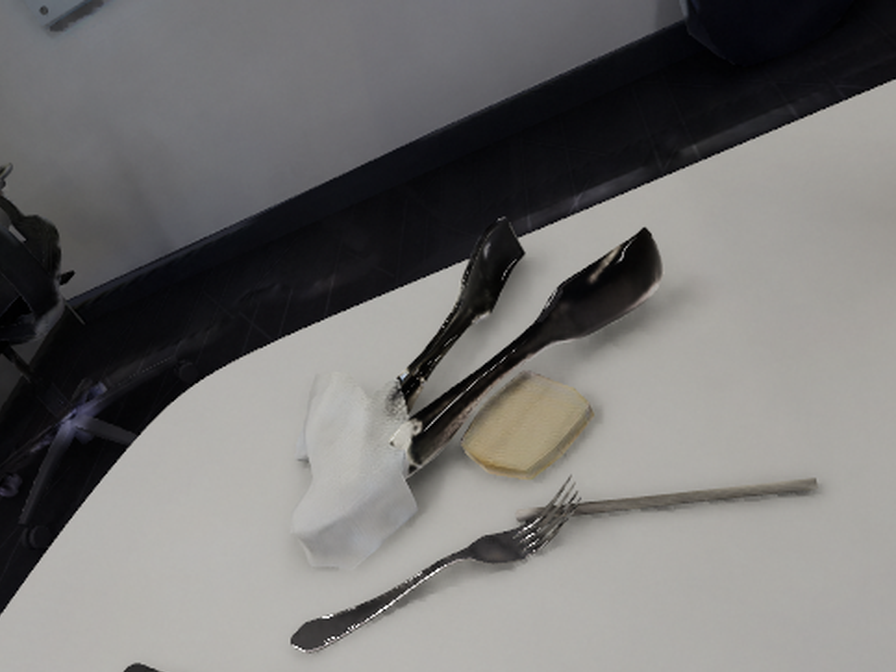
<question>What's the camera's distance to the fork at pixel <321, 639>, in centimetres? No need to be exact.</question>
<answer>48</answer>
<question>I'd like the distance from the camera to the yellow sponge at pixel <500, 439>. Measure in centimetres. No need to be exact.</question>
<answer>52</answer>
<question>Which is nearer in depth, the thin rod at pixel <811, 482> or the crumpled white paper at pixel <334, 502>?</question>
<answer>thin rod</answer>
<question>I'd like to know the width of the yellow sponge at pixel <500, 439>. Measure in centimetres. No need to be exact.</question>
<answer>7</answer>
